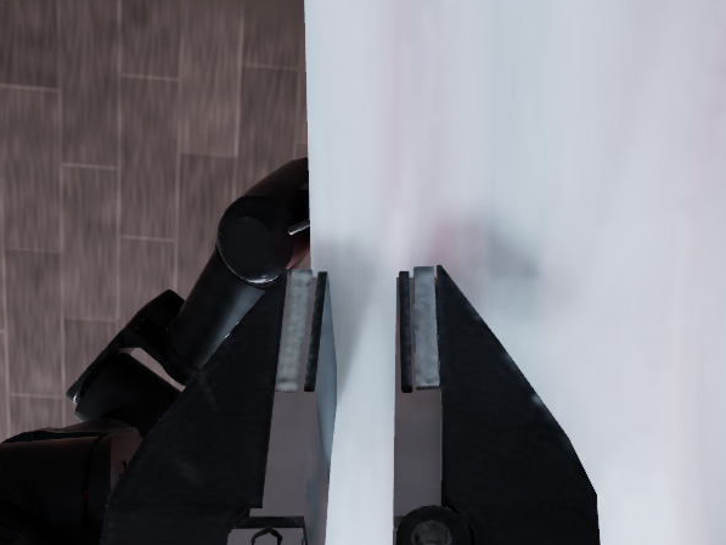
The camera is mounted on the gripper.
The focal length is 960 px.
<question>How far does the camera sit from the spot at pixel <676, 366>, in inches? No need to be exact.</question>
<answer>About 6 in from the camera.</answer>
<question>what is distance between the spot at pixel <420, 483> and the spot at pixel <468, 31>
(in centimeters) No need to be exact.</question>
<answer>I'd say 7 cm.</answer>
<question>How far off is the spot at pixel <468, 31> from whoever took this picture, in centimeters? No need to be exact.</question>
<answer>Depth: 14 cm.</answer>
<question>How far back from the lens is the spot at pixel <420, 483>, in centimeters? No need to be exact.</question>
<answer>That's 11 cm.</answer>
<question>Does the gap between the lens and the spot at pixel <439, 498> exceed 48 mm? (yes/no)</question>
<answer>yes</answer>
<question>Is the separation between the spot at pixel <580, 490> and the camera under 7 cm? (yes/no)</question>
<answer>no</answer>
